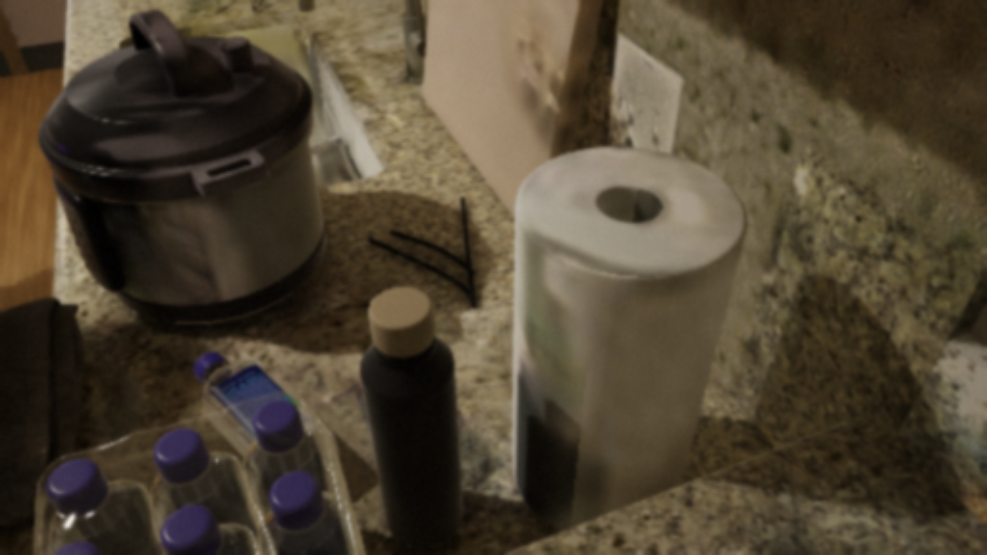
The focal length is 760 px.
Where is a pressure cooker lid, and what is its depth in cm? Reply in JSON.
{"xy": [220, 110], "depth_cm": 70.8}
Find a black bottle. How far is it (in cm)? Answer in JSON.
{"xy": [426, 421], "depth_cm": 51.9}
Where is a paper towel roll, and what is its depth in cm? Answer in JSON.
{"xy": [658, 226], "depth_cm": 47.8}
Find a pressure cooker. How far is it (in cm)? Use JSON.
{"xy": [207, 268], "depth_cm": 77.0}
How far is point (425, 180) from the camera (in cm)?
104.8
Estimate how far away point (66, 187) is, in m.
0.74
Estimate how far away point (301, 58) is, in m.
1.58
